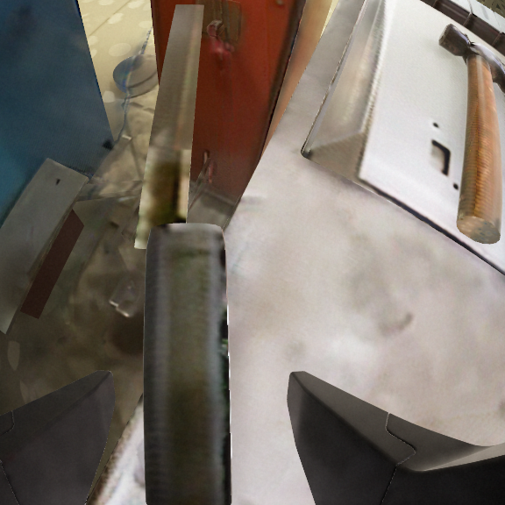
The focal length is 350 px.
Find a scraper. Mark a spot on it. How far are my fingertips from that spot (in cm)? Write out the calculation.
Where the fingertips would meet: at (200, 391), depth: about 9.1 cm
Scraper: at (191, 351), depth: about 11.7 cm
Forward = object depth - fingertip depth = 11.7 - 9.1 = 2.6 cm
Right of the fingertips: about -0.4 cm
Down from the fingertips: about -0.4 cm
Total distance = sqrt(forward^2 + right^2 + down^2) = sqrt(2.6^2 + (-0.4)^2 + (-0.4)^2) = 2.7 cm
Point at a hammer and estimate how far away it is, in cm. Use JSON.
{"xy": [481, 147], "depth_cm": 14.9}
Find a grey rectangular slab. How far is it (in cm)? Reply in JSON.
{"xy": [9, 291], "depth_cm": 66.7}
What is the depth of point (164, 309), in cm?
12.2
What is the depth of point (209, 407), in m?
0.111
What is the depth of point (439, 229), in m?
0.154
